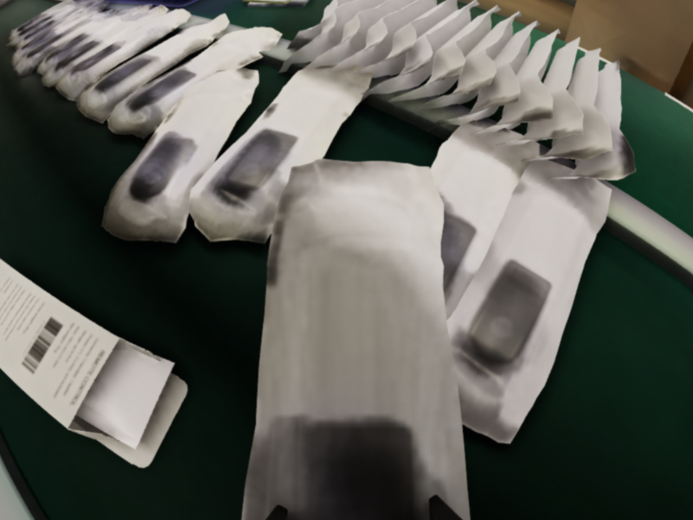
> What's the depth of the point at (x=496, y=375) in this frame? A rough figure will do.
20 centimetres
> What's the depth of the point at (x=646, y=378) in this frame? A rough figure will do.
21 centimetres
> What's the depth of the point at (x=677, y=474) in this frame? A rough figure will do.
17 centimetres
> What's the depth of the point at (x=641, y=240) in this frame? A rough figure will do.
26 centimetres
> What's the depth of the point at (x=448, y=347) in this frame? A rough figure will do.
15 centimetres
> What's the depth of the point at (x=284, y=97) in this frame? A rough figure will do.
34 centimetres
